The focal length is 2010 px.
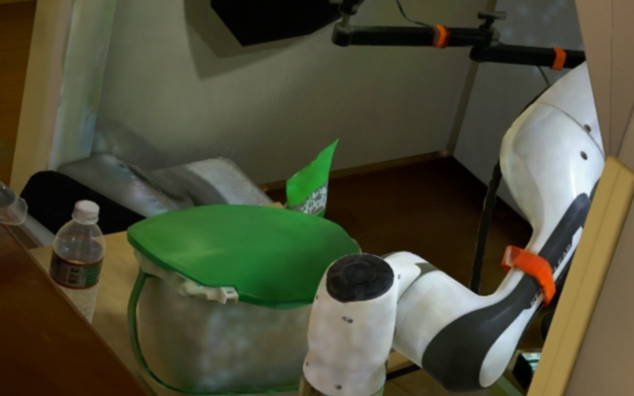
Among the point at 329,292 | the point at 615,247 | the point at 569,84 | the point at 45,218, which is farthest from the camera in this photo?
the point at 45,218

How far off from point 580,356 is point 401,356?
131.0cm

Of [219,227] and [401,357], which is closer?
[219,227]

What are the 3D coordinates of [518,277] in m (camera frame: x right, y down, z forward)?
(0.209, 0.082, 2.089)

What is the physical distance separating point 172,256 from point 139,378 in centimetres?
23.6

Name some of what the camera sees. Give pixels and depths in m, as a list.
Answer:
- green snack bag (311, 195): 2.622 m

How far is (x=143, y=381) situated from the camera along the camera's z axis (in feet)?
8.213

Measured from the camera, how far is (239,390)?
2408 millimetres

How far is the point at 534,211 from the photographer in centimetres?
213.2

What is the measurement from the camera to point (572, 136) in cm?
215.6

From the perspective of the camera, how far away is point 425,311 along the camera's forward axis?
2.073 m

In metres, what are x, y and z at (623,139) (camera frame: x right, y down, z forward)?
(0.197, -0.038, 1.296)

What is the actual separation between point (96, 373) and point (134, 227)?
0.754 ft

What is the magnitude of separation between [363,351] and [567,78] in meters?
0.399

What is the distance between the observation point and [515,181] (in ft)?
7.094

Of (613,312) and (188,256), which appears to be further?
(188,256)

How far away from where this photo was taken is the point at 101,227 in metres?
4.047

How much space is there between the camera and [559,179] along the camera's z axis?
84.09 inches
